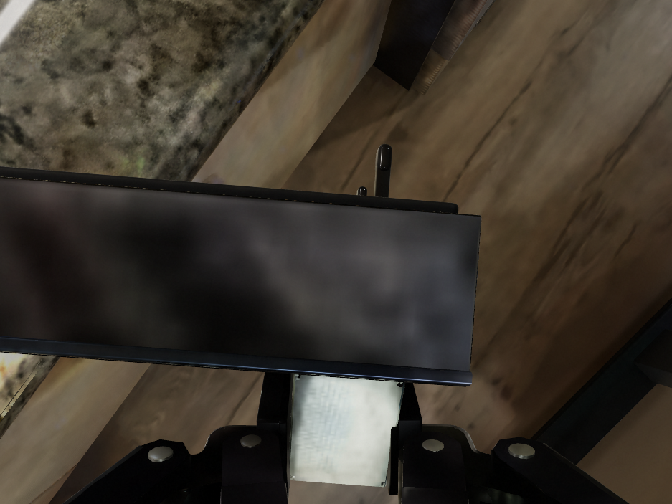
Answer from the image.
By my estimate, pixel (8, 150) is 16.3 inches from the camera.
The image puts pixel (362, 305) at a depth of 5.1 inches.
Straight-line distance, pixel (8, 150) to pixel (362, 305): 13.8 inches.
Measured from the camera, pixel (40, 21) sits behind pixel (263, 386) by 9.3 inches.
